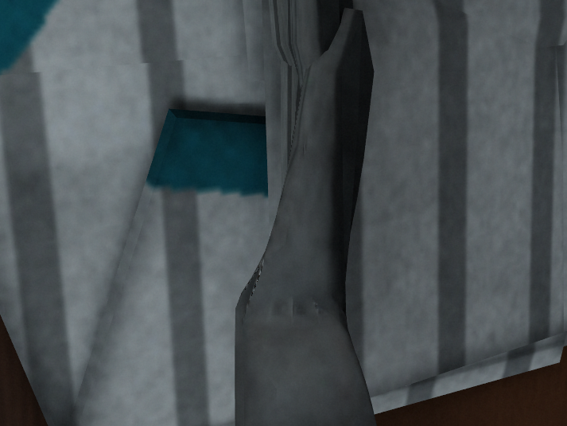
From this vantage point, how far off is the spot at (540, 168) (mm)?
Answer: 198
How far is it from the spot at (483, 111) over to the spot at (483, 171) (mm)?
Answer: 12
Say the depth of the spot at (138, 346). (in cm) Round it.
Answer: 18
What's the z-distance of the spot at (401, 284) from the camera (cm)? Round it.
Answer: 18
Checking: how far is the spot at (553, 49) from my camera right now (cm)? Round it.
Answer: 19
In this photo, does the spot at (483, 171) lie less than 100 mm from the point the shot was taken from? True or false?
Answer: false
